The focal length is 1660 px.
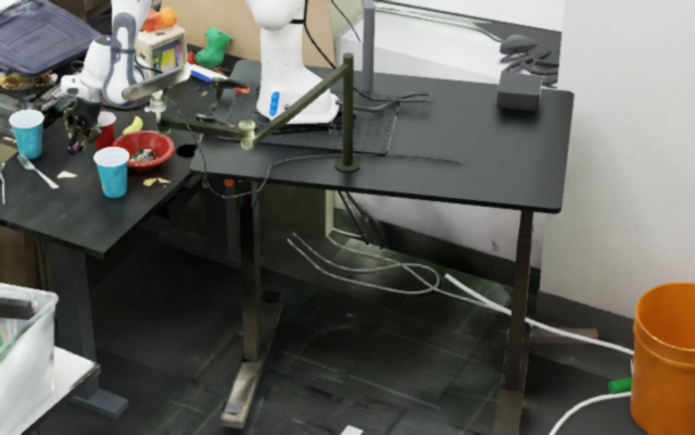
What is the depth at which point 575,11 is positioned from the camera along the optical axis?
4684mm

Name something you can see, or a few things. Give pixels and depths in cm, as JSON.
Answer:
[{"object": "green plush toy", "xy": [214, 44], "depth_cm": 508.4}, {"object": "blue cup", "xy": [109, 160], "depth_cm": 456.8}, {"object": "red bowl", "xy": [134, 139], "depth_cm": 473.9}]

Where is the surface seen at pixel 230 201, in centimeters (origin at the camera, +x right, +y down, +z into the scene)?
(-38.1, -5.1, 541.6)

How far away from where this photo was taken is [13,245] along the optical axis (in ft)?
16.544

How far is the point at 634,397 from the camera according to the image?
4889mm

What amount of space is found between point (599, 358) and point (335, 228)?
41.66 inches

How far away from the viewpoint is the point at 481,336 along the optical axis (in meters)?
5.255

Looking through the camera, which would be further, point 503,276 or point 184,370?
point 503,276

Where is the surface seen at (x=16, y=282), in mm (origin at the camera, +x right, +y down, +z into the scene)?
(-1015, 198, 5095)

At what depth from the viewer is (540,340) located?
5.223 meters

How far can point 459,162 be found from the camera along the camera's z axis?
4.383m

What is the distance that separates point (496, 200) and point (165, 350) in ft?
4.623

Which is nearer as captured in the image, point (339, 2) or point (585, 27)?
point (585, 27)

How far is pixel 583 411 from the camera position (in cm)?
496.7

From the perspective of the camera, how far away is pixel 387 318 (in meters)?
5.328

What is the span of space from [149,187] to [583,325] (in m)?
1.519

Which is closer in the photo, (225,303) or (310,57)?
(310,57)

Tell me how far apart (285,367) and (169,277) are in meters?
0.597
